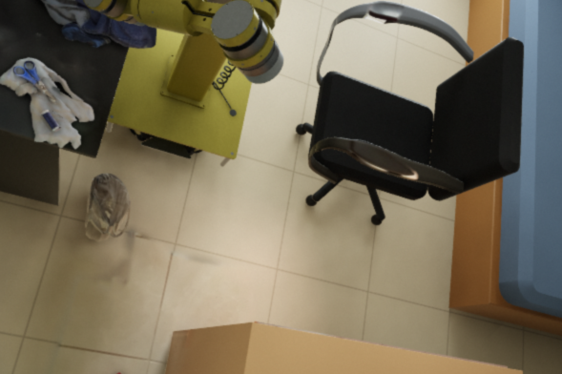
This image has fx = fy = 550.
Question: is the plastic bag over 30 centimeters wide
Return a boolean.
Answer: false

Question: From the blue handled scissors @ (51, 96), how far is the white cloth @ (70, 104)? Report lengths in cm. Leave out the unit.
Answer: 5

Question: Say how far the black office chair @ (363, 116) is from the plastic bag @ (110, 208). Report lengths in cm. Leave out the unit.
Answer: 102

